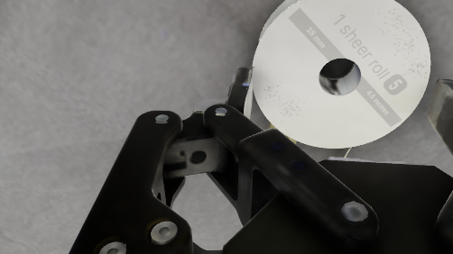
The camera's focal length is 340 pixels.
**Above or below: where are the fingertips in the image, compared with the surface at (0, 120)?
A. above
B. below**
A.

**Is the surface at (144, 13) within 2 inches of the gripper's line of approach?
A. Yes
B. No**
B.

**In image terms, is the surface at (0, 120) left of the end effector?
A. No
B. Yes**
B.

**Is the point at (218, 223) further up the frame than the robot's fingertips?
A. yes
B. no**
B.

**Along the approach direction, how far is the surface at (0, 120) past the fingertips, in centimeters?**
0.7 centimeters

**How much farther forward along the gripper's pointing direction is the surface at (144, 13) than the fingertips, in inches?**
0.3 inches

